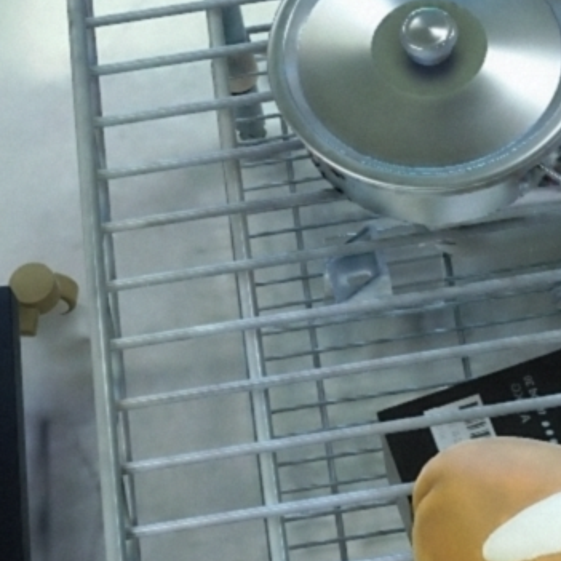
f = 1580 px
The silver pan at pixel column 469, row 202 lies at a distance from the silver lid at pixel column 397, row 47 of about 52 mm.
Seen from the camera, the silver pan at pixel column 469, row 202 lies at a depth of 466 mm.
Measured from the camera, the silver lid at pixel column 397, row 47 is 475 mm away.
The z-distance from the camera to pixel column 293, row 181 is 1181 mm.
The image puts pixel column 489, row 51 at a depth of 471 mm.
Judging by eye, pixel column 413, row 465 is 947 mm from the camera.
